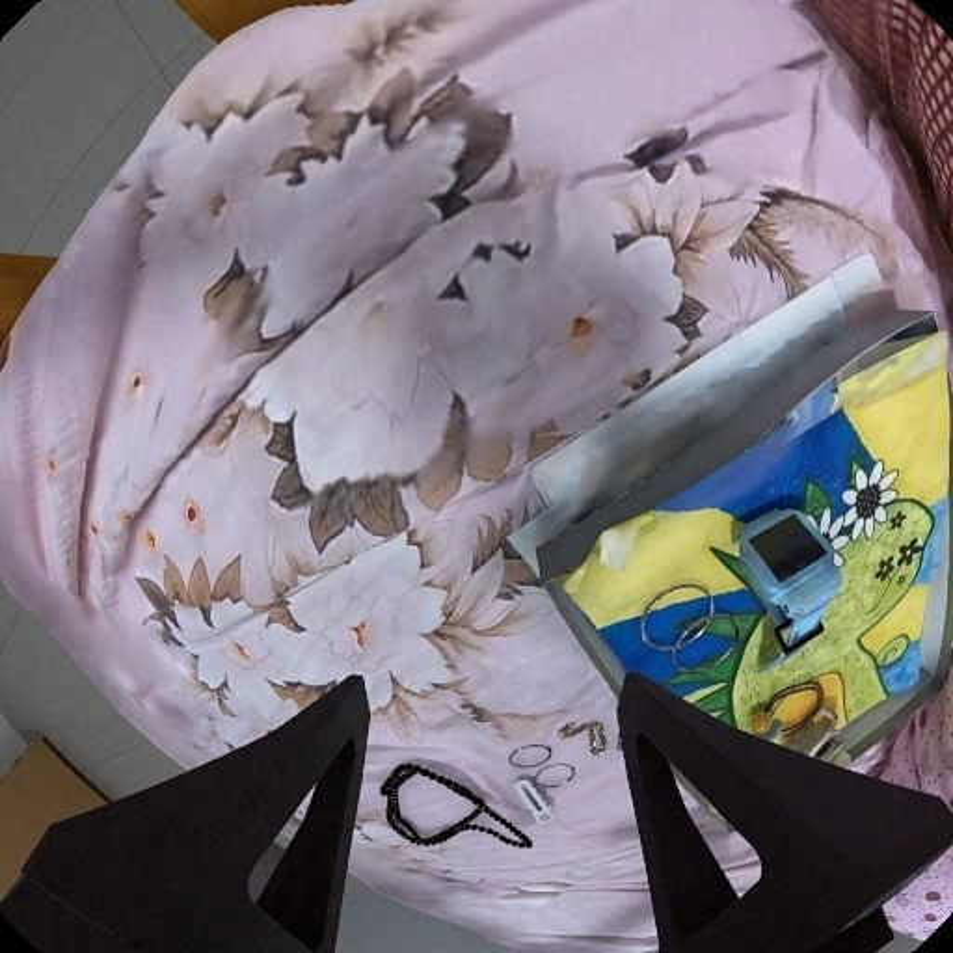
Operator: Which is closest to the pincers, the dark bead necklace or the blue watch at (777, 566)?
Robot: The blue watch
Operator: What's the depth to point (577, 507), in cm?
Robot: 21.7 cm
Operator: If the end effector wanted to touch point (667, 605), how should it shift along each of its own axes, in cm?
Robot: Right: 10.3 cm / down: 5.8 cm / forward: 12.2 cm
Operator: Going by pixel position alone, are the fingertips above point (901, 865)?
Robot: Yes
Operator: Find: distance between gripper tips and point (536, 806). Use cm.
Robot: 29.4 cm
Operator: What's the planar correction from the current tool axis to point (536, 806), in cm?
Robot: Right: 4.4 cm / down: 26.1 cm
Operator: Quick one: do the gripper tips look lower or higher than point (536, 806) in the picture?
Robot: Higher
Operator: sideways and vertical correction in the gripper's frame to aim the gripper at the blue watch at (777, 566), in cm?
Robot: Right: 13.9 cm / down: 1.5 cm
